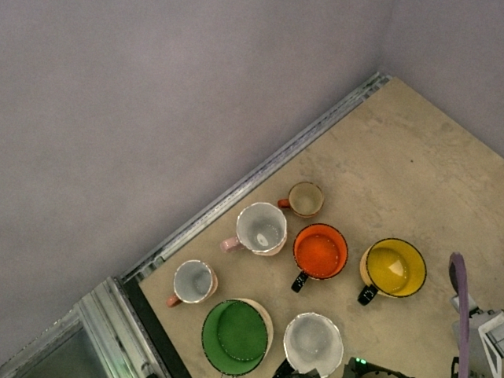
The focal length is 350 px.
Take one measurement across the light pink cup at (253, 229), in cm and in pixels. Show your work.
True span ≈ 8.1 cm
Endpoints: (252, 252), (256, 202)
Span in pixels = √((256 − 252)² + (252 − 202)²) = 50 px
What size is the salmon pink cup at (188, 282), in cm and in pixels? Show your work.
True span ≈ 7.4 cm
Endpoints: (173, 285), (216, 277)
Span in pixels = √((216 − 173)² + (285 − 277)²) = 44 px
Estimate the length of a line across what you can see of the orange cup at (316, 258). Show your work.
True span ≈ 8.7 cm
Endpoints: (294, 257), (347, 260)
Span in pixels = √((347 − 294)² + (260 − 257)²) = 53 px
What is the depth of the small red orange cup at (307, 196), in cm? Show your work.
True span ≈ 6.6 cm
Endpoints: (293, 211), (318, 186)
Span in pixels = √((318 − 293)² + (211 − 186)²) = 35 px
Depth = focal length × true span / span in pixels = 350 × 6.6 / 35 = 66.0 cm
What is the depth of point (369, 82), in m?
0.798
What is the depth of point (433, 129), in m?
0.701
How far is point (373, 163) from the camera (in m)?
0.695
